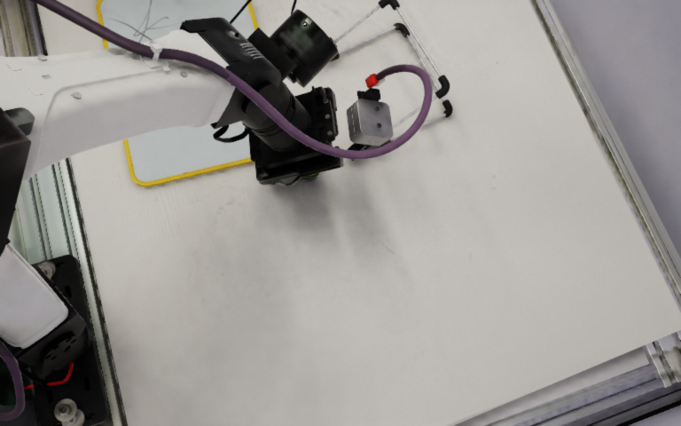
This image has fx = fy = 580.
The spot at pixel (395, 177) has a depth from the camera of 0.78 m.
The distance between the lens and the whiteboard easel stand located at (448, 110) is 0.80 m.
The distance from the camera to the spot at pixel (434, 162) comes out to 0.79 m.
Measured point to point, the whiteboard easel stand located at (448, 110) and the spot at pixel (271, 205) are 0.28 m apart.
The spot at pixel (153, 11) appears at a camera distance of 0.82 m.
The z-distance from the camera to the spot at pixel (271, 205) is 0.75 m.
